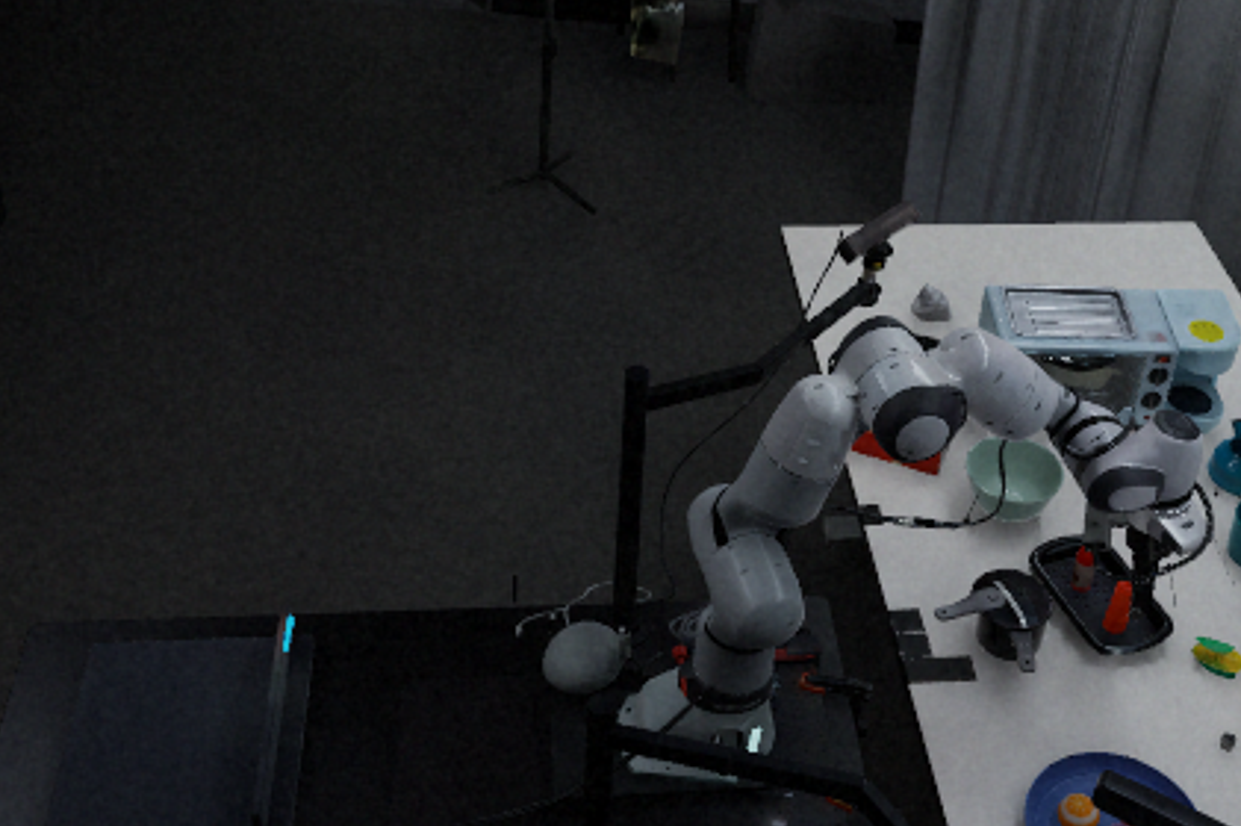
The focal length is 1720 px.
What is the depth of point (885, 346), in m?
2.17
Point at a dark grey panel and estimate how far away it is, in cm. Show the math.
Location: (201, 709)
Edges: (65, 744), (303, 730)
Apparent size = sqrt((303 - 65)^2 + (744 - 730)^2) = 238 px
Actual size: about 31.1 cm
Depth = focal length * actual size / apparent size = 1720 * 31.1 / 238 = 224.8 cm
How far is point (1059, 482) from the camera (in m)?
2.86
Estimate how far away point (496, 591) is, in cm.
368.0
